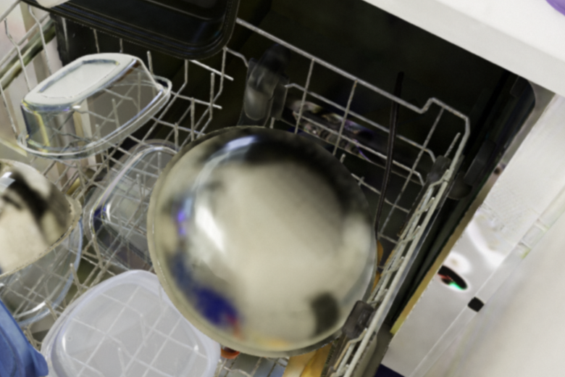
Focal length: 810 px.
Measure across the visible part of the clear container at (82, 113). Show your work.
True size ≈ 18.3 cm
Edge pixels: (23, 149), (146, 67)
Apparent size = sqrt((146 - 23)^2 + (149 - 67)^2) = 148 px
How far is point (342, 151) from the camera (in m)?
1.559
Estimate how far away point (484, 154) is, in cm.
97.0
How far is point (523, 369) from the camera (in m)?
0.657
